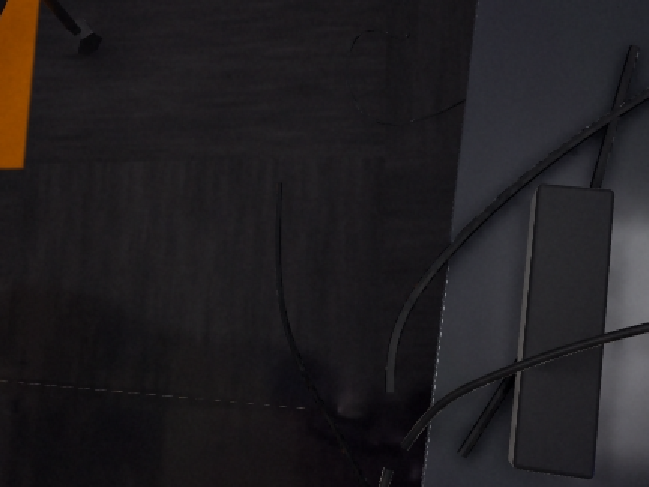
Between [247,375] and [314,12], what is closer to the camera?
[247,375]

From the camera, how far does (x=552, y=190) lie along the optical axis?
425 millimetres

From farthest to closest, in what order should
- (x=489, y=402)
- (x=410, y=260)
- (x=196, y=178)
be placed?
(x=196, y=178) > (x=410, y=260) > (x=489, y=402)

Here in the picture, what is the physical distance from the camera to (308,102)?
127.6 centimetres

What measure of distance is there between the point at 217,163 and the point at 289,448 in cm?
45.9

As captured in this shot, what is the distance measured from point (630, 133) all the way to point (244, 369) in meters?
0.849

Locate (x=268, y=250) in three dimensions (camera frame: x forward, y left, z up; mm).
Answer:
(1242, 88, -10)

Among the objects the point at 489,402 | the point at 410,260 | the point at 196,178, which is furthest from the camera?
the point at 196,178

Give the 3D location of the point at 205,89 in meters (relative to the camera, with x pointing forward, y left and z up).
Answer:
(1.308, 0.196, 0.252)

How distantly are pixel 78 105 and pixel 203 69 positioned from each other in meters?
0.221

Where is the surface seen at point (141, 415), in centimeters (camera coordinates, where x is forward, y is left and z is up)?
(122.5, 28.0, -26.4)

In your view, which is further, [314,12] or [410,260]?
[314,12]

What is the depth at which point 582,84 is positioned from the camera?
0.469 m

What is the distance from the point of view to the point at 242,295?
1.235m

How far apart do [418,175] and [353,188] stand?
101mm

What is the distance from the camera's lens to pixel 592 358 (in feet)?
1.333

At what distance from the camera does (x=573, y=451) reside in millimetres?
400

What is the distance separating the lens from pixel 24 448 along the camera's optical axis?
1.244 metres

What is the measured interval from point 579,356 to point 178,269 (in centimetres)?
92.5

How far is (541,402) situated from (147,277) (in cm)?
94.3

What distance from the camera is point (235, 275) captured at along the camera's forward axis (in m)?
1.242

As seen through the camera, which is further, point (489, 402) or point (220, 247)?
point (220, 247)

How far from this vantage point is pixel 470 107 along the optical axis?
1.564 feet
